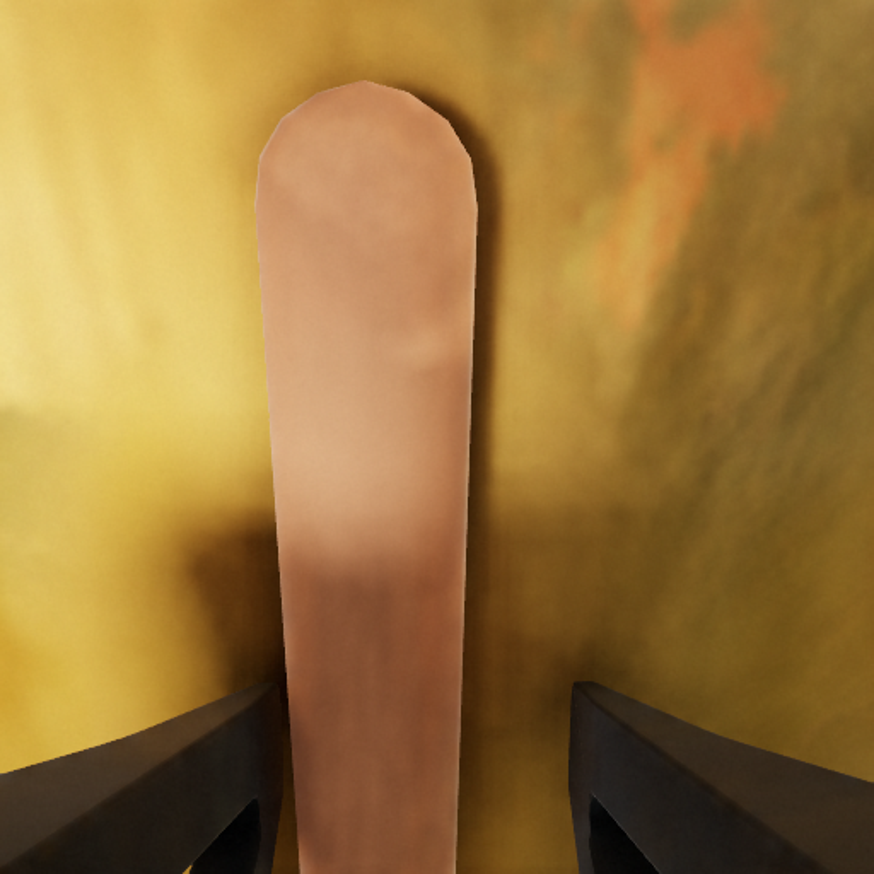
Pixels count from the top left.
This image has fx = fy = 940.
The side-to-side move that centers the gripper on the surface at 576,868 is 2.0 centimetres right.
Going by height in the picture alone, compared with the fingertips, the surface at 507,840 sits lower.
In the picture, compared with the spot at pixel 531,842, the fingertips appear higher.
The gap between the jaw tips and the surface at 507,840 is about 2.3 centimetres.
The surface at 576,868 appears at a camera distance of 12.6 centimetres.
